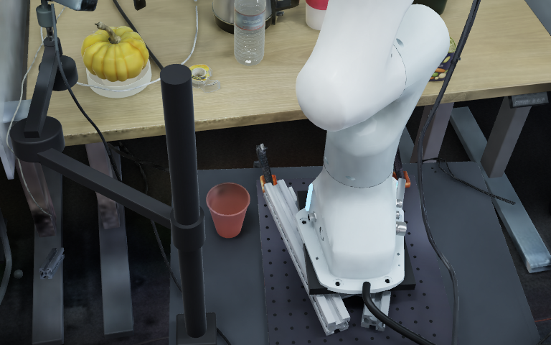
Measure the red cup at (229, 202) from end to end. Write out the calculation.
Real size ≈ 9.4 cm
Edges: (222, 183), (240, 232)
Size in the image = √((240 - 222)² + (232 - 183)²) = 52 px
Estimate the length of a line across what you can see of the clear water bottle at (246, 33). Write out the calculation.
Real size ≈ 6.4 cm
Edges: (233, 33), (264, 33)
Size in the image = 264 - 233 = 31 px
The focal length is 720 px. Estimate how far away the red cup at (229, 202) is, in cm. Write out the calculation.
Depth = focal length × real size / size in the image = 720 × 9.4 / 52 = 130.2 cm
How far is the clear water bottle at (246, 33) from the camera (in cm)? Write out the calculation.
Depth = focal length × real size / size in the image = 720 × 6.4 / 31 = 148.6 cm
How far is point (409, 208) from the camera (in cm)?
132.5
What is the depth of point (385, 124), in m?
1.034
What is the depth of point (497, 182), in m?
2.386
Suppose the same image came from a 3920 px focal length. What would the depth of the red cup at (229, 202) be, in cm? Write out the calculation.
Depth = focal length × real size / size in the image = 3920 × 9.4 / 52 = 708.6 cm
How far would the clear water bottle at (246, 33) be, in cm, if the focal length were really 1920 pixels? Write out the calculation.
Depth = focal length × real size / size in the image = 1920 × 6.4 / 31 = 396.4 cm
